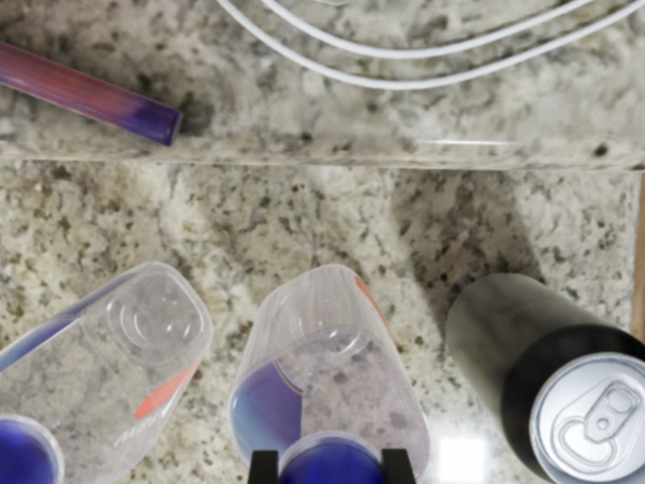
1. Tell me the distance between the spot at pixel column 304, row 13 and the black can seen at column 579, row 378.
Approximately 16.4 centimeters.
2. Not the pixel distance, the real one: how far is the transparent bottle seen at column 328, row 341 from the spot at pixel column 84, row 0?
Approximately 14.4 centimeters.
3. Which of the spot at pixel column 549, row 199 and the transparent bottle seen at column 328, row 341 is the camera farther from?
The spot at pixel column 549, row 199.
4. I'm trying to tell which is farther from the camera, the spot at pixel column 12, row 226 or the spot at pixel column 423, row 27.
The spot at pixel column 12, row 226.
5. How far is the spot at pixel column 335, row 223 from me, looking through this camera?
Approximately 32.5 centimeters.
